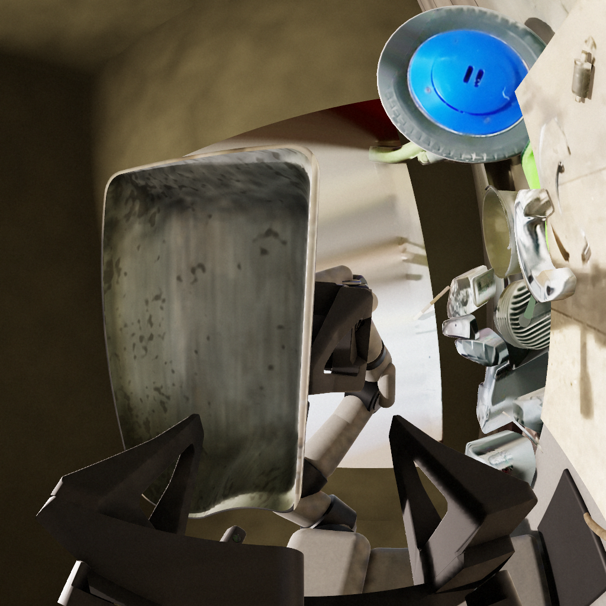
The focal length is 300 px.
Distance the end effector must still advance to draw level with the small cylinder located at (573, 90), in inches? 3.4 in along the approach axis.
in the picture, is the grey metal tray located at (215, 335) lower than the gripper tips No.
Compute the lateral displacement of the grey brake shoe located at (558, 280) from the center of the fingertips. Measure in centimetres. That's 27.2 cm right.
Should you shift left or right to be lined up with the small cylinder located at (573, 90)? Right, no doubt.
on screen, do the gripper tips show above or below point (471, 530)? In the photo, the gripper tips are above point (471, 530).
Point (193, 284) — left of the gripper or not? yes
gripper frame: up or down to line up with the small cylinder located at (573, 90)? For pointing at the small cylinder located at (573, 90), the required vertical shift in the gripper's own frame is up.
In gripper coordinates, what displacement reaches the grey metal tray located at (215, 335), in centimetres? It's 4.5 cm left, 2.6 cm up and 4.3 cm forward in the gripper's frame.
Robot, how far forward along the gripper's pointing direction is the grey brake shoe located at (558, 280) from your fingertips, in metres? Roughly 0.130 m ahead of the tips.
